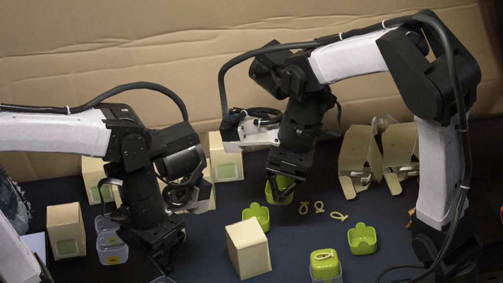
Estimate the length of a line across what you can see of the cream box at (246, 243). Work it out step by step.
Real span ≈ 8.6 cm
Opposite edges: (239, 221), (257, 275)
Span in the image = √((257 - 239)² + (275 - 221)²) = 57 px
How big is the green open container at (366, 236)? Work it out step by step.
Real span ≈ 4.3 cm
Opposite edges: (348, 240), (376, 237)
Span in the image = √((376 - 348)² + (240 - 237)²) = 28 px
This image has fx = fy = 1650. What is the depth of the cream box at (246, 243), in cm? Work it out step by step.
Depth = focal length × real span / span in the image = 1650 × 8.6 / 57 = 248.9 cm
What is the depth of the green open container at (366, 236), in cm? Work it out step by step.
Depth = focal length × real span / span in the image = 1650 × 4.3 / 28 = 253.4 cm
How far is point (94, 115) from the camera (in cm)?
223.2
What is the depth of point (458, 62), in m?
2.17
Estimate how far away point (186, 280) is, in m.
2.51
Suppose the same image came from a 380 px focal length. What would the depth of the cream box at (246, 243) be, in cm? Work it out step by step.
Depth = focal length × real span / span in the image = 380 × 8.6 / 57 = 57.3 cm
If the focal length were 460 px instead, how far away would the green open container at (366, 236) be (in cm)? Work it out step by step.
Depth = focal length × real span / span in the image = 460 × 4.3 / 28 = 70.6 cm
